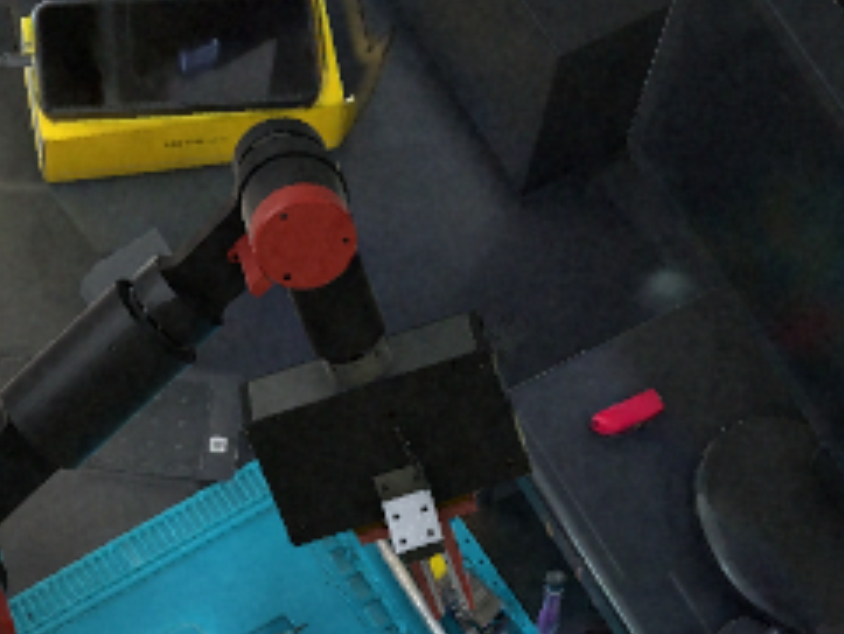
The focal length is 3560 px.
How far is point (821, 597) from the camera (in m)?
2.05
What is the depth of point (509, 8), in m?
2.17
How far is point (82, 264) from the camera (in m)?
2.29
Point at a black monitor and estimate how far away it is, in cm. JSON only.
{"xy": [758, 120], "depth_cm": 187.2}
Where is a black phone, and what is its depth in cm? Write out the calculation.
Position in the image: (148, 40)
Opposite edges: (0, 63), (318, 48)
Span in pixels = √((318 − 0)² + (63 − 48)²) = 318 px
Actual span ≈ 20.4 cm
Distance = focal length × actual span / span in pixels = 3560 × 20.4 / 318 = 228.4 cm
